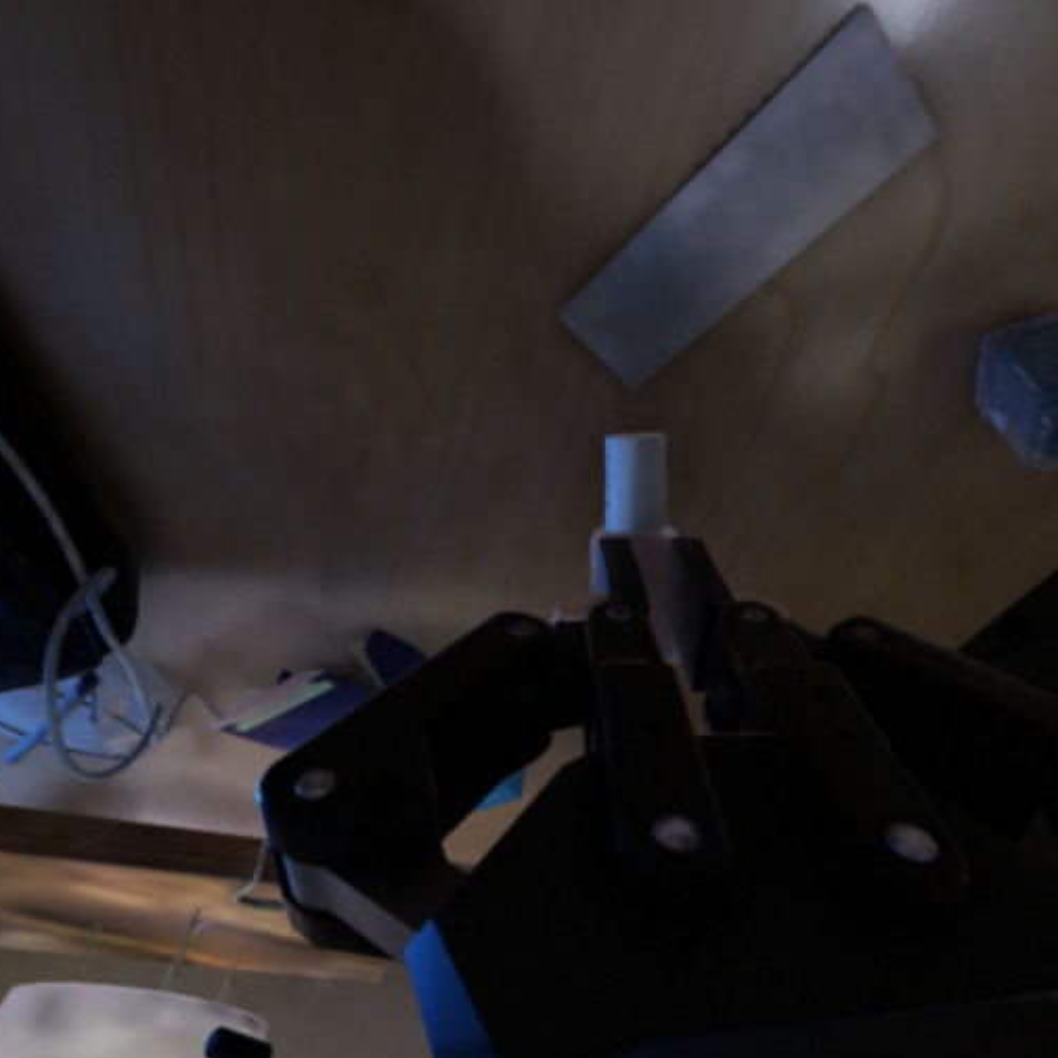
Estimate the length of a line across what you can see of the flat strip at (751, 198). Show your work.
Real span: about 3.5 cm
Endpoints: (712, 159), (802, 249)
Span in the image = sqrt((802 - 712)^2 + (249 - 159)^2) = 127 px
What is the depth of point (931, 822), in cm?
7.5
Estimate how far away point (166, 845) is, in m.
0.70
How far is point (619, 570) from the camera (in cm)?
14.7
